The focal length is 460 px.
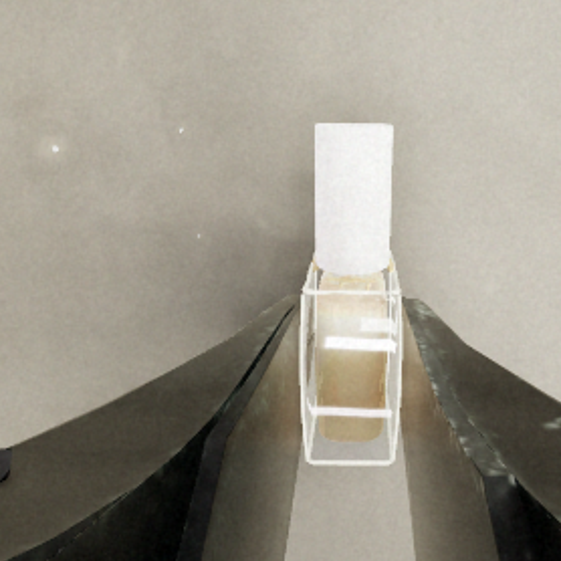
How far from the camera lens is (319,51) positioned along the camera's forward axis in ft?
0.37

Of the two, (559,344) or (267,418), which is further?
(559,344)

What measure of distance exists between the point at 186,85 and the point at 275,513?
98mm

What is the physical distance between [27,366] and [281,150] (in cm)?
9.0

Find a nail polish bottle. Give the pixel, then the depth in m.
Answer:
(364, 380), 0.088 m

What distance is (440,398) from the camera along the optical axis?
4.9cm

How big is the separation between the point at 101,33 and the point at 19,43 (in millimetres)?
20

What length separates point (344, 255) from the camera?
87 mm

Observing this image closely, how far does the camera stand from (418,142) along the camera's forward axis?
11.5cm

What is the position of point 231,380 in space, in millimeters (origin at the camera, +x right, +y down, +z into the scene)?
(-5, 11, 56)

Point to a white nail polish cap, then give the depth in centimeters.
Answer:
(366, 182), 8.1 centimeters

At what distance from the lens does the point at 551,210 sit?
0.379 feet

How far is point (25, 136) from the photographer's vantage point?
5.00 inches

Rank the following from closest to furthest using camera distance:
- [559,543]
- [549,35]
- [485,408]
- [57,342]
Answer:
[559,543], [485,408], [549,35], [57,342]

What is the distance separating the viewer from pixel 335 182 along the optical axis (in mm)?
83

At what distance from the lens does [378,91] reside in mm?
113

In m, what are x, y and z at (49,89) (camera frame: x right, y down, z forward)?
(-0.056, -0.049, 0.123)

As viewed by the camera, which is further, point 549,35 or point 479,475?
point 549,35

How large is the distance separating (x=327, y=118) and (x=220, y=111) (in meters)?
0.03
